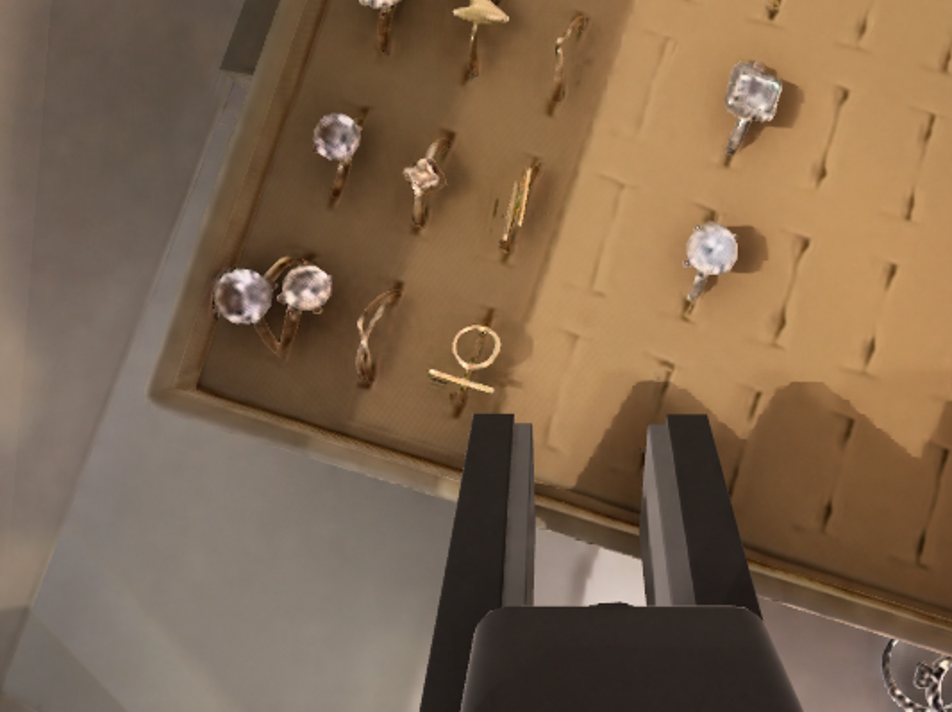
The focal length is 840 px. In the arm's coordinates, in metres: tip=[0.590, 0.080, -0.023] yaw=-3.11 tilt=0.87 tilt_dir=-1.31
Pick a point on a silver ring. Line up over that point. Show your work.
Silver ring: at (890, 645)
Spot straight below the gripper: (621, 484)
Gap right in the image ~ 0.055 m
Gap up in the image ~ -0.036 m
Image right, in the arm's axes = (cos(yaw), sin(yaw)) = (cos(-3.11), sin(-3.11)) = (-1.000, -0.032)
Image up, in the arm's axes = (-sin(yaw), cos(yaw)) = (0.032, -1.000)
Move = gap right * image right + gap up * image up = 0.055 * (-1.000, -0.032) + (-0.036) * (0.032, -1.000) = (-0.056, 0.034) m
New position = tip + move = (0.590, 0.080) + (-0.056, 0.034) = (0.534, 0.114) m
Length of the move = sqrt((-0.056)**2 + 0.034**2) = 0.066 m
Lined up before moving (within 0.02 m)? 0.066 >= 0.02, so no
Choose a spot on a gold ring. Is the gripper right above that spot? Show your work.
Gold ring: at (476, 11)
Spot straight below the gripper: (621, 484)
Gap right in the image ~ -0.026 m
Gap up in the image ~ 0.097 m
Image right, in the arm's axes = (cos(yaw), sin(yaw)) = (cos(-3.11), sin(-3.11)) = (-1.000, -0.032)
Image up, in the arm's axes = (-sin(yaw), cos(yaw)) = (0.032, -1.000)
Move = gap right * image right + gap up * image up = -0.026 * (-1.000, -0.032) + 0.097 * (0.032, -1.000) = (0.029, -0.096) m
New position = tip + move = (0.590, 0.080) + (0.029, -0.096) = (0.619, -0.016) m
Length of the move = sqrt(0.029**2 + (-0.096)**2) = 0.100 m
Lined up (within 0.02 m)? 0.100 >= 0.02, so no
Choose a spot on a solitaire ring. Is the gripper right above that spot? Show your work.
Solitaire ring: at (718, 247)
Spot straight below the gripper: (621, 484)
Gap right in the image ~ 0.021 m
Gap up in the image ~ 0.045 m
Image right, in the arm's axes = (cos(yaw), sin(yaw)) = (cos(-3.11), sin(-3.11)) = (-1.000, -0.032)
Image up, in the arm's axes = (-sin(yaw), cos(yaw)) = (0.032, -1.000)
Move = gap right * image right + gap up * image up = 0.021 * (-1.000, -0.032) + 0.045 * (0.032, -1.000) = (-0.020, -0.046) m
New position = tip + move = (0.590, 0.080) + (-0.020, -0.046) = (0.570, 0.034) m
Length of the move = sqrt((-0.020)**2 + (-0.046)**2) = 0.050 m
Lined up (within 0.02 m)? 0.050 >= 0.02, so no
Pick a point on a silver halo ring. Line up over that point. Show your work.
Silver halo ring: at (761, 90)
Spot straight below the gripper: (621, 484)
Gap right in the image ~ 0.031 m
Gap up in the image ~ 0.078 m
Image right, in the arm's axes = (cos(yaw), sin(yaw)) = (cos(-3.11), sin(-3.11)) = (-1.000, -0.032)
Image up, in the arm's axes = (-sin(yaw), cos(yaw)) = (0.032, -1.000)
Move = gap right * image right + gap up * image up = 0.031 * (-1.000, -0.032) + 0.078 * (0.032, -1.000) = (-0.029, -0.079) m
New position = tip + move = (0.590, 0.080) + (-0.029, -0.079) = (0.561, 0.001) m
Length of the move = sqrt((-0.029)**2 + (-0.079)**2) = 0.084 m
Lined up before moving (within 0.02 m)? 0.084 >= 0.02, so no
